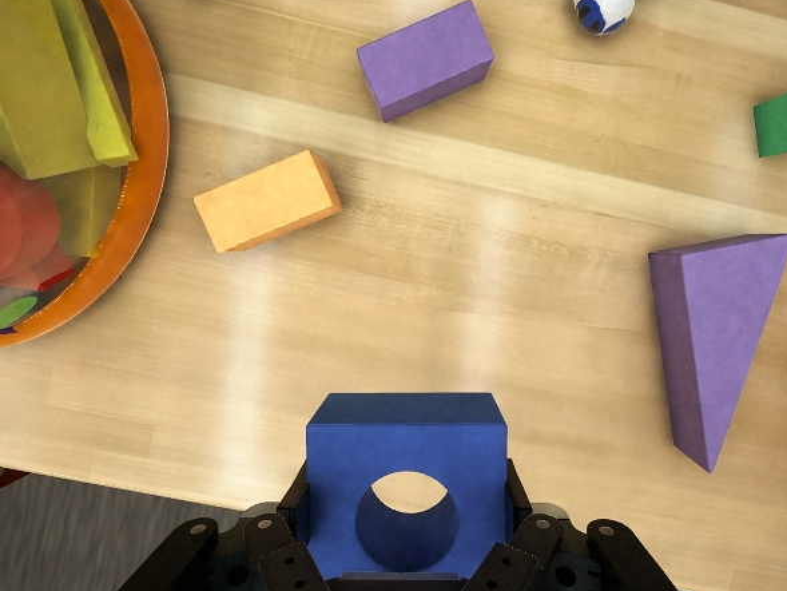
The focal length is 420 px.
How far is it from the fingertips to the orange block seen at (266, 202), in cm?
~17 cm.

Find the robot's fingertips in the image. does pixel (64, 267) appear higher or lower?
Higher.

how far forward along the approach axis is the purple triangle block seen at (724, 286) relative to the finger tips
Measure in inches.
~3 in.

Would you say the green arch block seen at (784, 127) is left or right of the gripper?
Right.

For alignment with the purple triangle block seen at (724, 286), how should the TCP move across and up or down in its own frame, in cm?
20 cm right, 7 cm up.

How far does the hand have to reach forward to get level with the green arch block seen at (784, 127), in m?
~0.10 m.

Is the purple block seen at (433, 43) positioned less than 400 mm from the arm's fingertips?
Yes.

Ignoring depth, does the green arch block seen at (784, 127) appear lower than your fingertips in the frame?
No.

